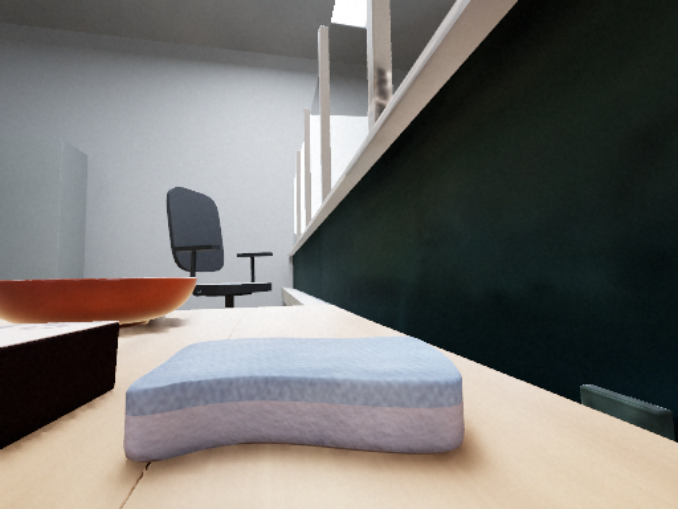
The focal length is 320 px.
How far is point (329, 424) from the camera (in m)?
0.09
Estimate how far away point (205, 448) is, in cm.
9.6
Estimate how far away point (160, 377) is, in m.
0.10
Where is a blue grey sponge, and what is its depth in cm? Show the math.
Pixel: (338, 412)
Opposite edges: (125, 402), (463, 392)
Span in pixels = √((463 - 125)² + (402 - 392)²) = 338 px
Actual span ≈ 9.4 cm
Depth = focal length · actual span / span in pixels = 320 · 9.4 / 338 = 8.9 cm
